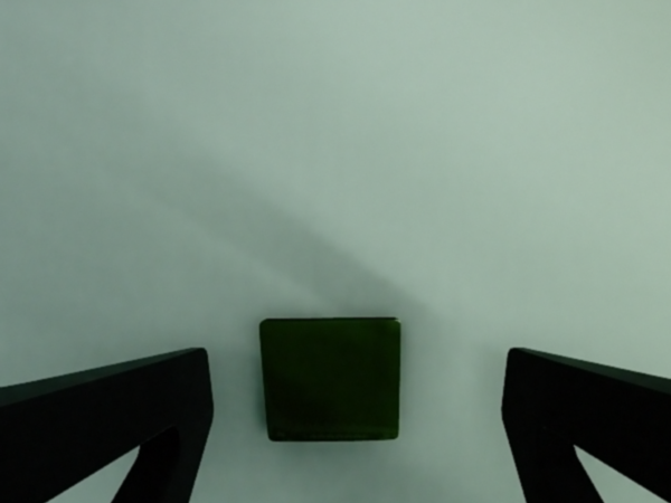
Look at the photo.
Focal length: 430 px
[INFO] Cam view up-or-down from the gripper axis for the surface at (342, 405): Down.
[INFO] gripper-frame in-plane end effector move to the surface at (15, 293): Left by 75 mm, then up by 9 mm.
[INFO] fingertip line-up move for the surface at (126, 467): Left by 58 mm, then down by 37 mm.
